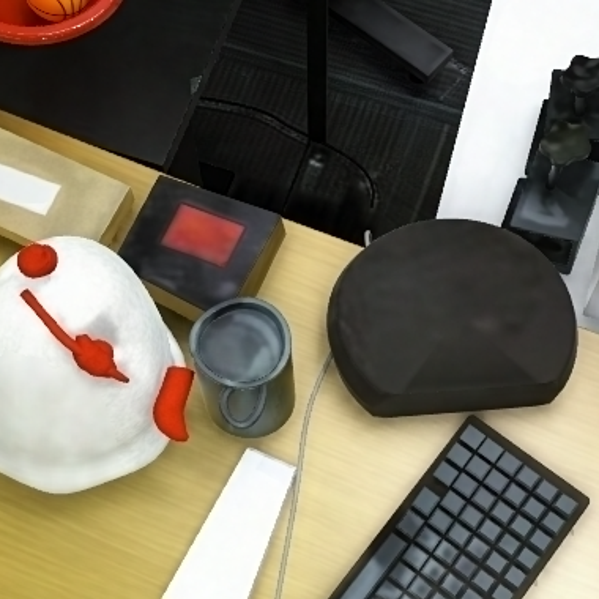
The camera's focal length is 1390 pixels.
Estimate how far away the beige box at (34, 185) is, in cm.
123.2
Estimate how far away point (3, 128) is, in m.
1.31
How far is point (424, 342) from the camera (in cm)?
117.3
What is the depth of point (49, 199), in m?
1.23
